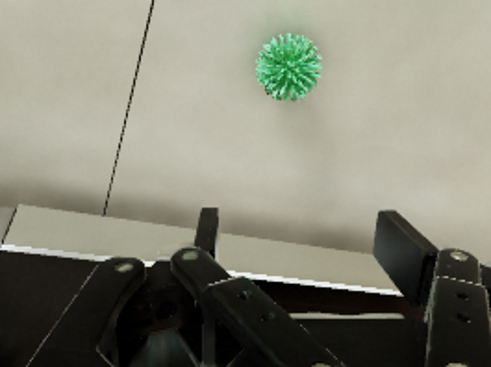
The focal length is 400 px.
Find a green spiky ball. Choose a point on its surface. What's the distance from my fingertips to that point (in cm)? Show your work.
Where the fingertips would meet: pixel (296, 224), depth ≈ 17.3 cm
Green spiky ball: pixel (293, 71), depth ≈ 22.6 cm
Ahead = object depth - fingertip depth = 22.6 - 17.3 = 5.3 cm
Right of the fingertips ≈ 0.7 cm
Down from the fingertips ≈ -8.0 cm
Distance = √(ahead² + right² + down²) = √(5.3² + 0.7² + (-8.0)²) = 9.6 cm
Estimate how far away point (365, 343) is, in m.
0.088
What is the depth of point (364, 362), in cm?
8.3
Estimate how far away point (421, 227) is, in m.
0.415
